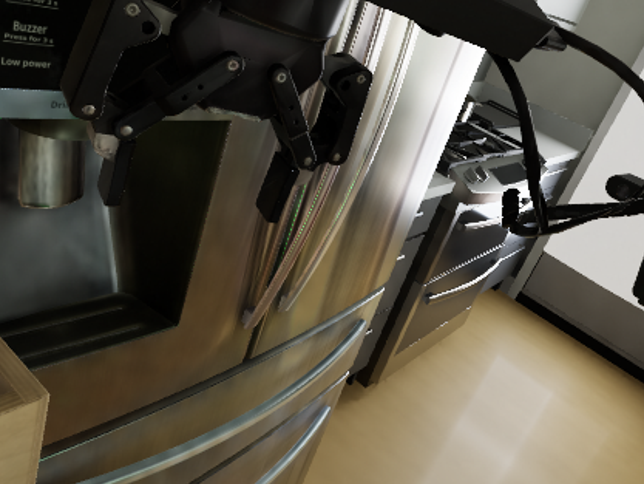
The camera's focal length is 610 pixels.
Please estimate how far pixel [504, 223] lies from pixel [57, 109]. [inches] Format: JSON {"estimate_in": 15.2}
camera to pixel [329, 384] longer than camera to pixel [64, 330]? Format: JSON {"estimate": true}
What is the true 3D distance from pixel [229, 234] to pixel [329, 384] (inches)? Format: JSON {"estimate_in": 26.5}
Tell me: pixel [215, 104] or pixel [229, 234], which is nearer the camera? Format: JSON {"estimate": "pixel [215, 104]"}
Does the camera see pixel [57, 109] at a greater distance than pixel [504, 223]? Format: JSON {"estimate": true}
Depth estimate for pixel [203, 361], please. [inches] Format: JSON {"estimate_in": 33.9}
